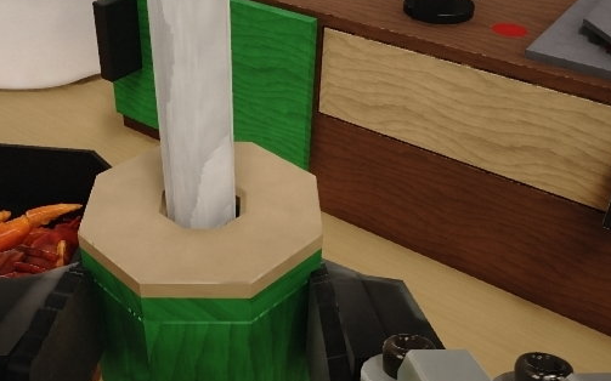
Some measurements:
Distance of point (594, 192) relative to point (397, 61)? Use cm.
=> 9.7cm
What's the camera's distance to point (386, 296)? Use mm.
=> 100mm
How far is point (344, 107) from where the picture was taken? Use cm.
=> 33.9cm
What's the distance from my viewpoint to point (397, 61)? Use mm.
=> 310mm
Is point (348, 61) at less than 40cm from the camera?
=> yes
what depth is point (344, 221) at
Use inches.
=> 14.8in
